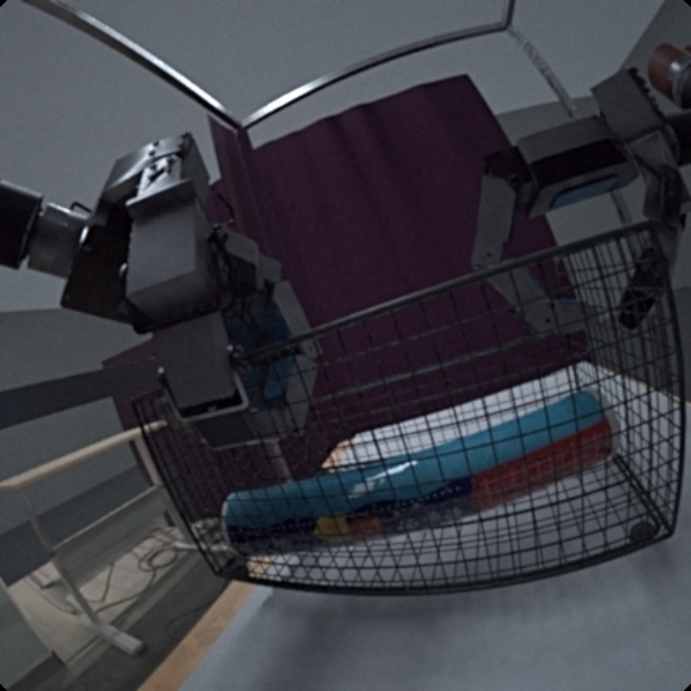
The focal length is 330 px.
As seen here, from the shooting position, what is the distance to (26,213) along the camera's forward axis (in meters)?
0.108

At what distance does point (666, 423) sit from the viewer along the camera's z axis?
9.27 inches

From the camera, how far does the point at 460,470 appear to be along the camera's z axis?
0.190 m

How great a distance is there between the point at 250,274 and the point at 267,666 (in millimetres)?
278

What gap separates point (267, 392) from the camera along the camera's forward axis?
0.715 feet

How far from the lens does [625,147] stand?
4.49 inches

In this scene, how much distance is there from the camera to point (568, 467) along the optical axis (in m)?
0.173

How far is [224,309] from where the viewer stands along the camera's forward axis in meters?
0.223

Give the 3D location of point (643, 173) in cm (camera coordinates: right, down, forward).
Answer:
(16.1, -9.3, 11.1)

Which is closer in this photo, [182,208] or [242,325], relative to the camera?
[182,208]

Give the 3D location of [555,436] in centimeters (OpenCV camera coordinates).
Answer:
(13.4, 5.8, 17.9)

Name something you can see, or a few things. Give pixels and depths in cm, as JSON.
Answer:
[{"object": "black wire basket", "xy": [637, 539], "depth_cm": 10.6}]

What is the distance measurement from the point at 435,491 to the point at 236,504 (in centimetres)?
14.8

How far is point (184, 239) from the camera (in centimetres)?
11.6

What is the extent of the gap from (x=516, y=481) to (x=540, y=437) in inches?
1.24

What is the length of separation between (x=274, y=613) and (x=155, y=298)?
268mm

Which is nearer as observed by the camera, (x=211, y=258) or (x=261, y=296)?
(x=211, y=258)

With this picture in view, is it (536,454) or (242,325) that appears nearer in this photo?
(536,454)
